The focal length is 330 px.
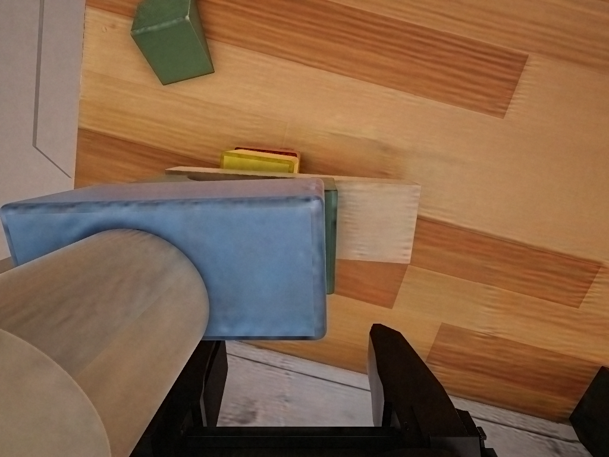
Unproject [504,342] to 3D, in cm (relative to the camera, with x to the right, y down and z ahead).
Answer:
(12.4, 7.1, 20.7)

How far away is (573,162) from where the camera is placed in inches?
6.98

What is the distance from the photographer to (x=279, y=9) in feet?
0.545

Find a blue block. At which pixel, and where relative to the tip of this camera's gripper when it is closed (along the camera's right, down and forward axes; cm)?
[250, 275], offset (-0.7, -3.5, -6.6)

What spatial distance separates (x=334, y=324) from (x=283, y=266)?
16.1 centimetres

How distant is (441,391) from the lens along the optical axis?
9.4 cm

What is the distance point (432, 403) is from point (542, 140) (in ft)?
0.510

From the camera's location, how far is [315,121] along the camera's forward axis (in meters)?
0.179

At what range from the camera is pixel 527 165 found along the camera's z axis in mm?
179

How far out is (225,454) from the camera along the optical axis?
8.2 cm

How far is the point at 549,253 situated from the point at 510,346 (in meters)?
0.062

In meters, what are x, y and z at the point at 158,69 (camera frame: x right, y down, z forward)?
(-0.074, -0.081, 0.170)

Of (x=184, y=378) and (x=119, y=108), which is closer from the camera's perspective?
(x=184, y=378)

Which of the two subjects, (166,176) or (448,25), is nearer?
(166,176)

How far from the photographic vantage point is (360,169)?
184mm

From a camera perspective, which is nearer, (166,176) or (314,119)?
(166,176)

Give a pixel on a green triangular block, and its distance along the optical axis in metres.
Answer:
[173, 41], 0.159 metres

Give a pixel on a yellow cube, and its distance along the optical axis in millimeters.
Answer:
(236, 157), 128 millimeters

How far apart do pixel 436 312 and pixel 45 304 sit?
20.5 centimetres

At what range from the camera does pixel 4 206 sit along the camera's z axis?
0.060 meters
